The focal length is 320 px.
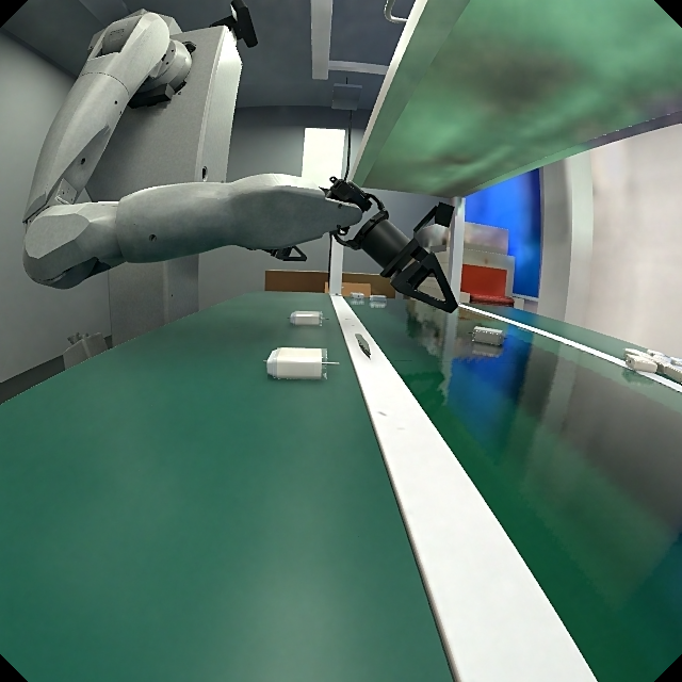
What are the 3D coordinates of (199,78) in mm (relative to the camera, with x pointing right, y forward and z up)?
(-291, 454, 542)

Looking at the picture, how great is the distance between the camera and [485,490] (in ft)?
0.45

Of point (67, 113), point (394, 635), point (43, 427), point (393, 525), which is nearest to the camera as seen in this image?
point (394, 635)

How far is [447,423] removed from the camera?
21.1 cm

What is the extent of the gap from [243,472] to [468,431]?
14.7cm

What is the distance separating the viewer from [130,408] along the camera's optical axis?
7.50 inches

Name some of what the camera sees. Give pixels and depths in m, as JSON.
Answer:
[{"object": "white rounded box", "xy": [481, 337], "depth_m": 0.482}]

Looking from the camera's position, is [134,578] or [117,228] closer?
[134,578]

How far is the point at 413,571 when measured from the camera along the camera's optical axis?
8.9 centimetres

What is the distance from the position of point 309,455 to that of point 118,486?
0.331 ft

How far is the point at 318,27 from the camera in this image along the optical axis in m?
0.64

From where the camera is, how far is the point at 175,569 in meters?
0.08

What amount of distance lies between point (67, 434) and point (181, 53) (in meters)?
0.71

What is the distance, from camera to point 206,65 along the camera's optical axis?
446 millimetres

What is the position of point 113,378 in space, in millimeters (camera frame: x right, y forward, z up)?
(-207, 238, -34)

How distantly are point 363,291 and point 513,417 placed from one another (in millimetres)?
2011

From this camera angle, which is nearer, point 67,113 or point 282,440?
point 282,440

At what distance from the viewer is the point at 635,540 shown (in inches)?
3.14
